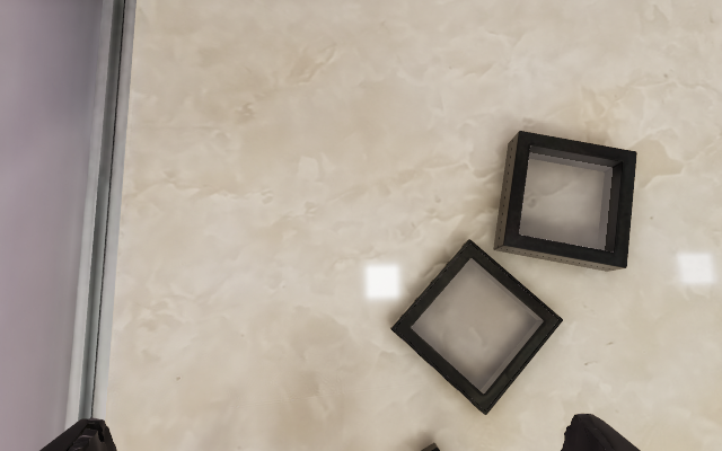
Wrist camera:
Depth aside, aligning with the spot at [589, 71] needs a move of 15.7 cm to the right and 1.7 cm up.
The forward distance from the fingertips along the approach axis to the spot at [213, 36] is 27.4 cm.
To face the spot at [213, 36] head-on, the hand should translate 8.9 cm to the left and 3.6 cm up.
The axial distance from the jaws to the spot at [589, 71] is 25.5 cm.
